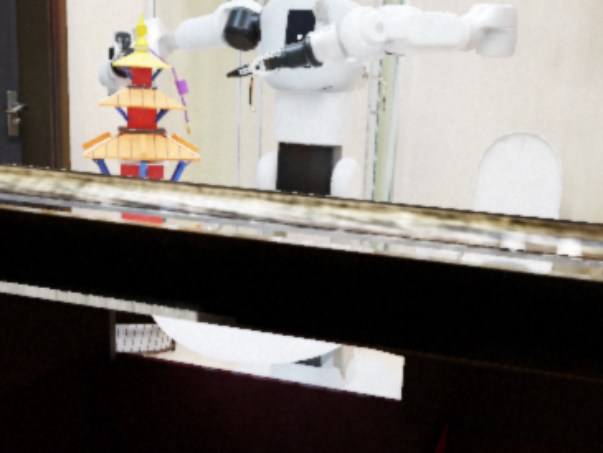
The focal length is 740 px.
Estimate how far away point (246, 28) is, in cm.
197.3
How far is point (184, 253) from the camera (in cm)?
111.2
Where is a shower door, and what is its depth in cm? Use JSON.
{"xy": [367, 151], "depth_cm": 325.7}
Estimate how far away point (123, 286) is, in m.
1.155
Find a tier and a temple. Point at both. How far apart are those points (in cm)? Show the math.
Tier: at (137, 113), depth ≈ 154.7 cm
Temple: at (149, 149), depth ≈ 151.1 cm
Offset in the image plane ≈ 8.8 cm
Depth offset = 154.7 − 151.1 = 3.6 cm
Straight-line distance = √(offset in the image plane² + depth offset²) = √(8.8² + 3.6²) = 9.5 cm
